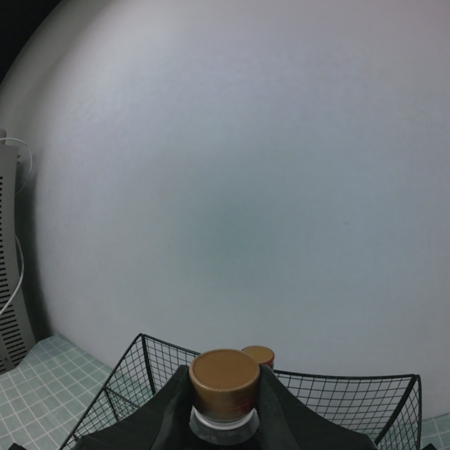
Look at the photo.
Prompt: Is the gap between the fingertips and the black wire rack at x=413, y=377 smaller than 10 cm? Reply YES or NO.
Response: NO

